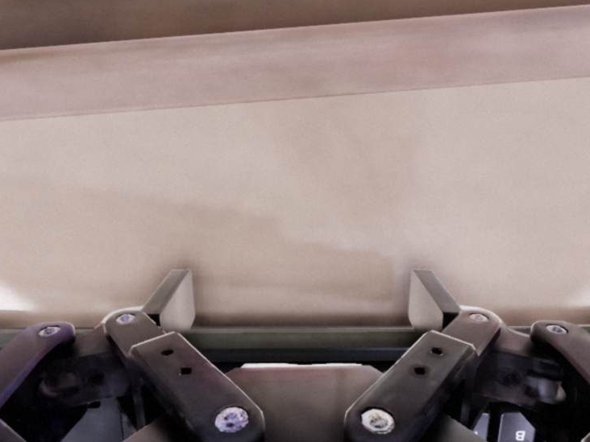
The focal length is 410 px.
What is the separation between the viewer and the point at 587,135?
0.152 metres

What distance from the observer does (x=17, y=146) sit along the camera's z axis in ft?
0.505

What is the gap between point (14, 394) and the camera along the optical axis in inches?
3.43

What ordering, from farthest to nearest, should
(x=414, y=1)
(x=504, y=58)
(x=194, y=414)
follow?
(x=414, y=1)
(x=504, y=58)
(x=194, y=414)

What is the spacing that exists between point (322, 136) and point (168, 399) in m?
0.105

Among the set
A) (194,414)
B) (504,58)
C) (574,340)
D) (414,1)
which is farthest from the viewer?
(414,1)

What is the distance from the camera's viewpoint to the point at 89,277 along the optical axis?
6.59 inches

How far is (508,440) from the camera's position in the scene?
6.34 inches

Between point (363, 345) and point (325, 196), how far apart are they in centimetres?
5.9

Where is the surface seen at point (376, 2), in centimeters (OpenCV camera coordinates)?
(4.1, -11.0, 20.6)

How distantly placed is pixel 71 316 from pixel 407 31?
175 mm

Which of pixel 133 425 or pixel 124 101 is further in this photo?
pixel 124 101

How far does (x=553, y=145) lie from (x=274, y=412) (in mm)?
141

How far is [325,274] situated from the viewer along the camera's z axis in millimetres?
167

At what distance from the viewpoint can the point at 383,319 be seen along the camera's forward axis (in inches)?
6.78

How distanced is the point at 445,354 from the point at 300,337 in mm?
77

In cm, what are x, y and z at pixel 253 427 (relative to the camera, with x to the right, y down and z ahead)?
(-0.7, 3.6, 7.0)

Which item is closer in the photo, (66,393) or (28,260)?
(66,393)

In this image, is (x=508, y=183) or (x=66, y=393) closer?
(x=66, y=393)

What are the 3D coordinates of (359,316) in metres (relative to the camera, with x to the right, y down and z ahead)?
(0.028, 0.041, 0.172)

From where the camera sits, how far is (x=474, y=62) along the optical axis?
146mm

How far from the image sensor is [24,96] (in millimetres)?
149

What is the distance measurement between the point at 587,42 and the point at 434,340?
4.99 inches
